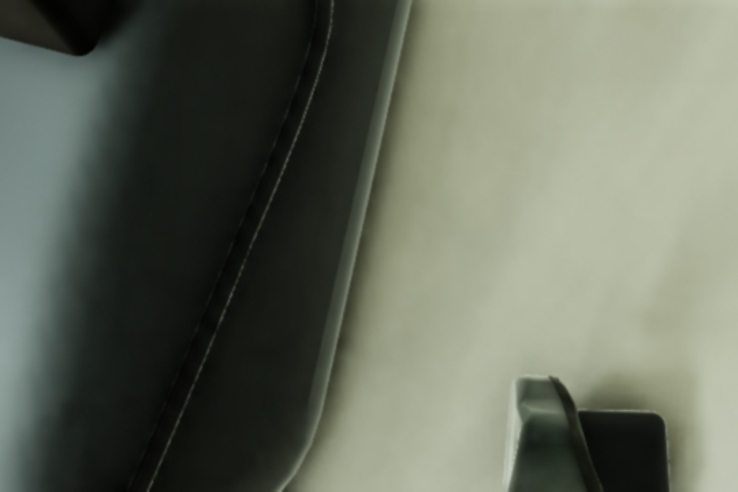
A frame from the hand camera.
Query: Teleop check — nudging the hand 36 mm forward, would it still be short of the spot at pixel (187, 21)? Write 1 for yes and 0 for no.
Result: 1
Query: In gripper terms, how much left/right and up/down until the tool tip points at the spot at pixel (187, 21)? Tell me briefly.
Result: The move is 85 mm left and 50 mm up.
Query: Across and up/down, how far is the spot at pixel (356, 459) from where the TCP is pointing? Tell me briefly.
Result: Go 48 mm left and 26 mm down.
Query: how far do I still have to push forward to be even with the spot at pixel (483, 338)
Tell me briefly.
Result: Estimated 36 mm.
